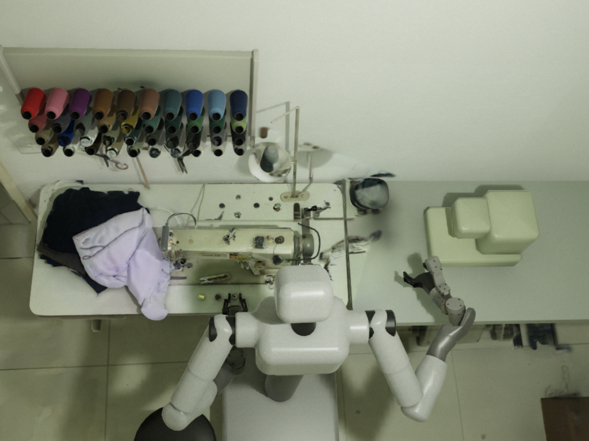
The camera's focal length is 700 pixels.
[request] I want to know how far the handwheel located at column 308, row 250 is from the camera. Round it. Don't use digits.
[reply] two hundred forty-one centimetres
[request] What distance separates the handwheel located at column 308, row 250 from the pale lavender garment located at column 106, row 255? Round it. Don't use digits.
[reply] seventy-two centimetres
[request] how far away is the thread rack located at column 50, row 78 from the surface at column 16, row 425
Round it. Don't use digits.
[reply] one hundred seventy-six centimetres
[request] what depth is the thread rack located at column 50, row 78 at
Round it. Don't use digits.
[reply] one hundred ninety-seven centimetres
